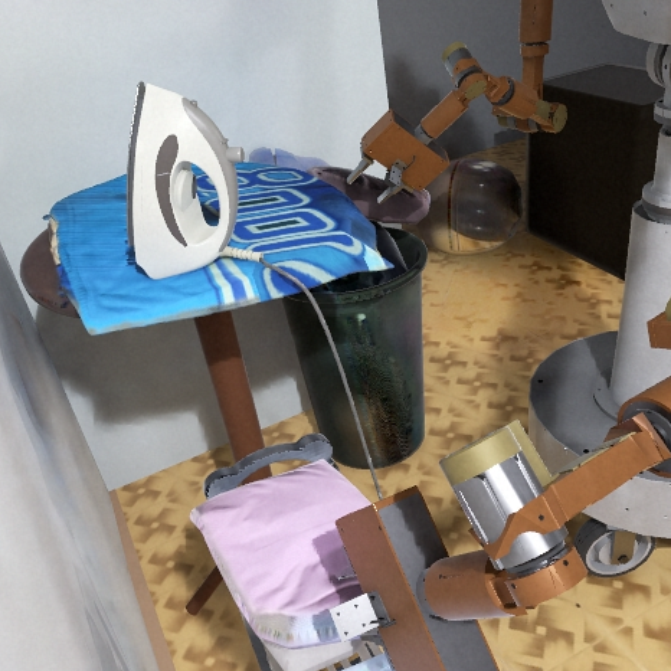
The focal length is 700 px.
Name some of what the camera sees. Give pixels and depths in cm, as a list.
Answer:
- white steam iron [177, 143]: 88.1 cm

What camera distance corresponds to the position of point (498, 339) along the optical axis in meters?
2.352

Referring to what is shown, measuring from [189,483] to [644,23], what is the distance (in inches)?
60.11

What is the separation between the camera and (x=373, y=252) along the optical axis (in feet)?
3.363

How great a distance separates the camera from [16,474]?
676mm

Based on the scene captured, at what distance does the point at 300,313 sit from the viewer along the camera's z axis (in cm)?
166.2

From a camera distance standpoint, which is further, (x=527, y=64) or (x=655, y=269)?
(x=527, y=64)

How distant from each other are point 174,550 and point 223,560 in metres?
1.087

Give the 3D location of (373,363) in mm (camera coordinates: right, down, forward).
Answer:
(93, 69, 1694)

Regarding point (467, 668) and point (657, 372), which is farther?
point (657, 372)

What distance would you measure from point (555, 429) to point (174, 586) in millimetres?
949

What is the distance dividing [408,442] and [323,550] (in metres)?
1.169

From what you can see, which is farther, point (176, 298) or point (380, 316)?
point (380, 316)

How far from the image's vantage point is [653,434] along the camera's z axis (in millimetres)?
435

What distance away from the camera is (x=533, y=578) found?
386 mm

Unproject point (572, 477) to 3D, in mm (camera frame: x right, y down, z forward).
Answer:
(143, 85, 415)

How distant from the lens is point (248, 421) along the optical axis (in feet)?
4.476

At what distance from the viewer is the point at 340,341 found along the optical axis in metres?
1.657
